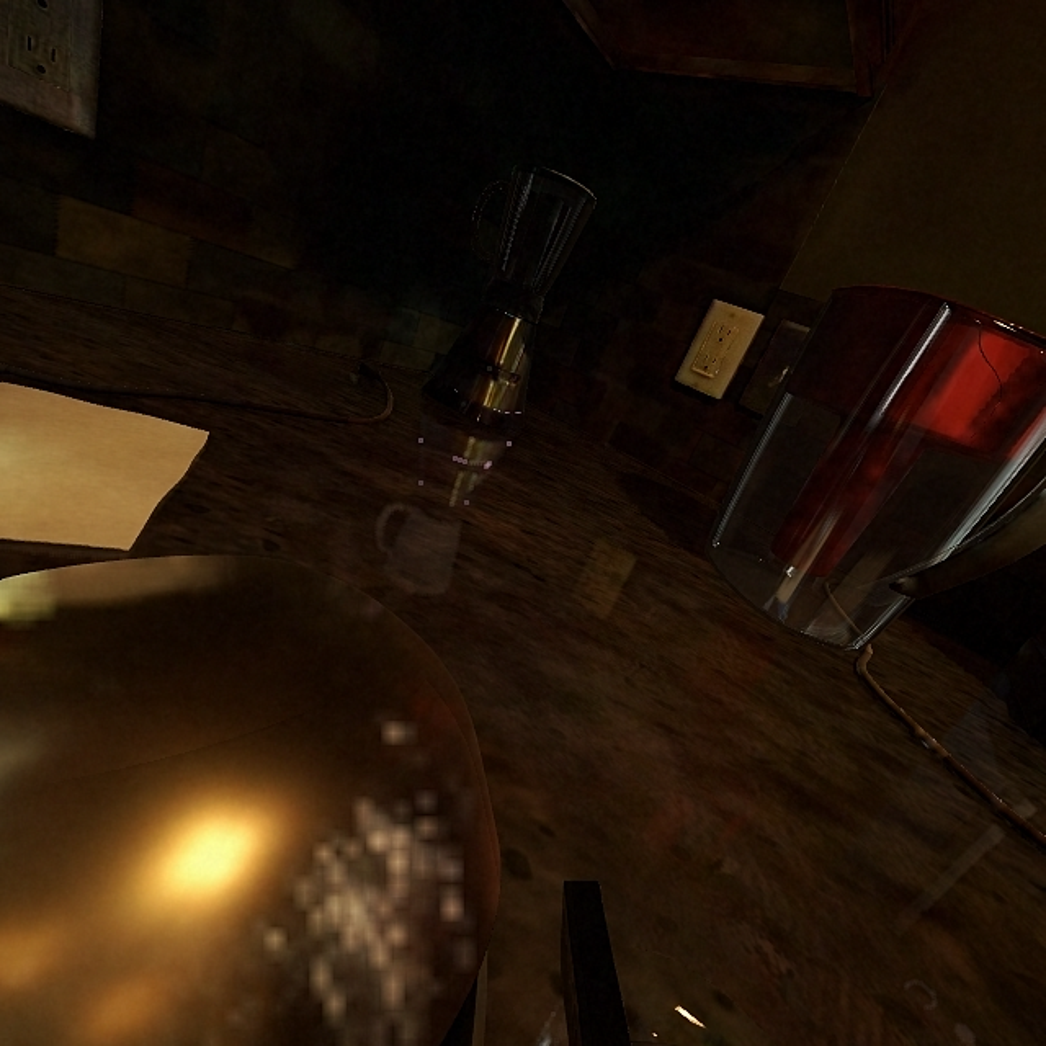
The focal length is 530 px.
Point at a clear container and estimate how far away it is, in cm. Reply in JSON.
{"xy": [814, 543], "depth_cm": 37.7}
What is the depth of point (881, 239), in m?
0.624
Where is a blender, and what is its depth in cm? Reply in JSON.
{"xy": [469, 386], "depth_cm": 65.3}
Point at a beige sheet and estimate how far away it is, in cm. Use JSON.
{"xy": [80, 451], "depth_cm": 25.9}
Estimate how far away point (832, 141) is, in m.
0.640
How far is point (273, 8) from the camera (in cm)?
47.5
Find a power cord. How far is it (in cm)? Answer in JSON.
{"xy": [1014, 816], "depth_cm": 27.7}
